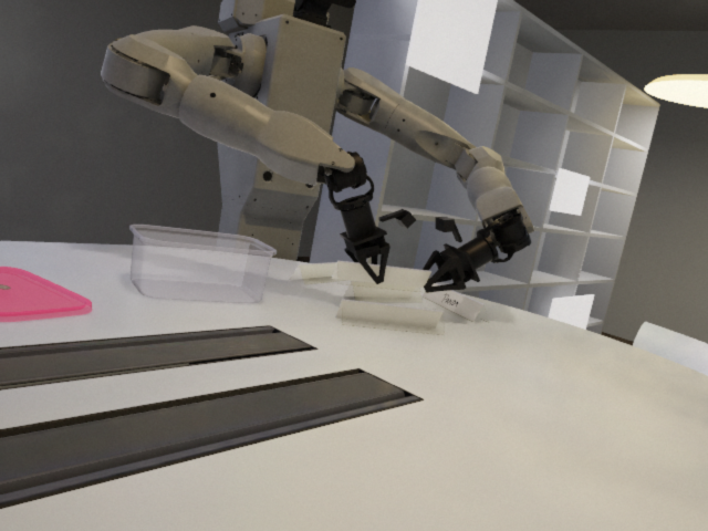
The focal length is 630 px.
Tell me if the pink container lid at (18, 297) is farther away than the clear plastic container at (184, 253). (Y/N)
N
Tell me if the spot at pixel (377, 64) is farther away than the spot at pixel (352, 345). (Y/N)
Y
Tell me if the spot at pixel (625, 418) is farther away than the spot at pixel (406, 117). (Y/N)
N
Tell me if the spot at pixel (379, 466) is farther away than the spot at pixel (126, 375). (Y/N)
N
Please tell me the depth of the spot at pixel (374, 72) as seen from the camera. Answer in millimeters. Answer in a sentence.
The camera depth at the spot at pixel (374, 72) is 2627 mm.
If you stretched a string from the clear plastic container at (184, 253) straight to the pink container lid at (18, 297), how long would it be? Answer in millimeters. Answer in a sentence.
In the real scene, the clear plastic container at (184, 253) and the pink container lid at (18, 297) are separated by 254 mm, point to point.
